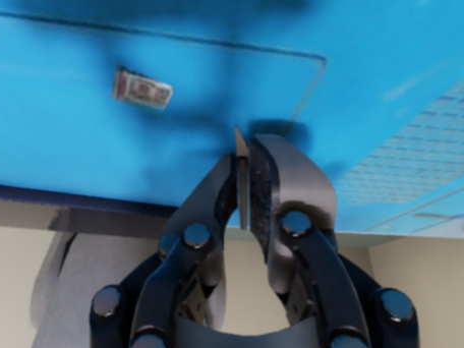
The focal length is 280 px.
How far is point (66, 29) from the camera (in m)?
0.074
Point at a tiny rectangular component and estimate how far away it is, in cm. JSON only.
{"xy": [137, 83], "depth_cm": 8.9}
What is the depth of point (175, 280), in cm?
7.2
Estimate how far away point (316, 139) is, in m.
0.121
